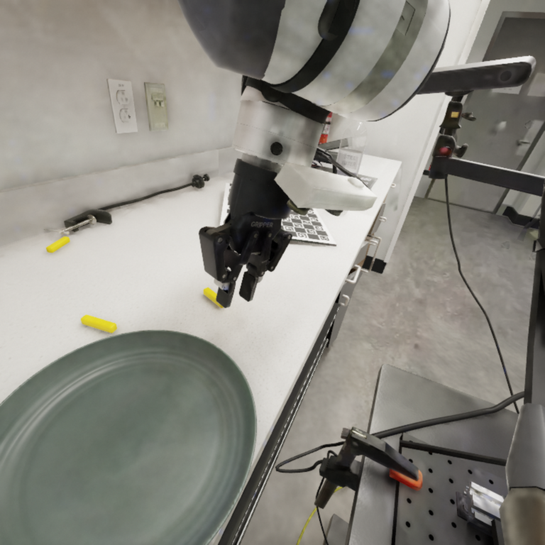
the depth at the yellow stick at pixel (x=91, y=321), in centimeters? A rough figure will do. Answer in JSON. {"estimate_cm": 40}
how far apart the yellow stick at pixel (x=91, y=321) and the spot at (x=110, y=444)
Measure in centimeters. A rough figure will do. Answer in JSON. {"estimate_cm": 19}
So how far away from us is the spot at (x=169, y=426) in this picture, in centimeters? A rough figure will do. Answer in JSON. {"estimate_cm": 30}
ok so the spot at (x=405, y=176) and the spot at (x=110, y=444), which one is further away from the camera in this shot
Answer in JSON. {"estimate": "spot at (x=405, y=176)"}
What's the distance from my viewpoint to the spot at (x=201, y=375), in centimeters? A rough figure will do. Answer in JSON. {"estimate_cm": 36}
